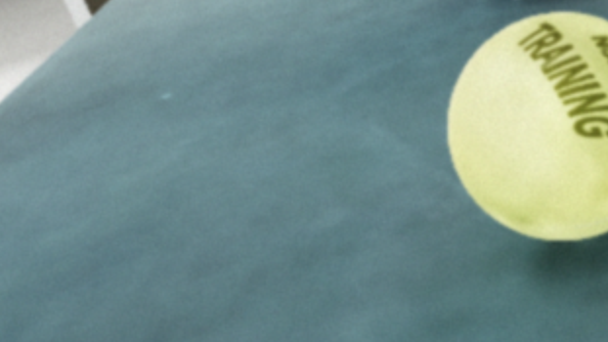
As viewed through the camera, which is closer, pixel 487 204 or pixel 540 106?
pixel 540 106

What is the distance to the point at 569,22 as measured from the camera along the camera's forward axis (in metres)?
0.302

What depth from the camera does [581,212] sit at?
0.297 m

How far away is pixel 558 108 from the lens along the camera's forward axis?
0.288m

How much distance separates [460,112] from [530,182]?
3.0 centimetres

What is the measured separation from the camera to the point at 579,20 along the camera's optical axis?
0.303m

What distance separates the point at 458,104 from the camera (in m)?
0.311

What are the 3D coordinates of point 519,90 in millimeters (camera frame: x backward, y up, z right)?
(-293, 21, 58)

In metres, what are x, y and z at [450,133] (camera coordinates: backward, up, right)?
(-0.317, 0.011, 0.042)

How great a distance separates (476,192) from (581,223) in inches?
1.23

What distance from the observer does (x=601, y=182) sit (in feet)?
0.954

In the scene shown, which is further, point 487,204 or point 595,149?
point 487,204

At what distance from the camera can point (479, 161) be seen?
303 millimetres

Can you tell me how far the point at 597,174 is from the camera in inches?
11.40

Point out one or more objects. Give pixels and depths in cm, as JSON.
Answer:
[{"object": "yellow tennis ball", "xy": [575, 157], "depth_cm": 28.8}]

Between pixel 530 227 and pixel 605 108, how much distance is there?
0.042 metres

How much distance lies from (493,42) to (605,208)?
2.22 inches
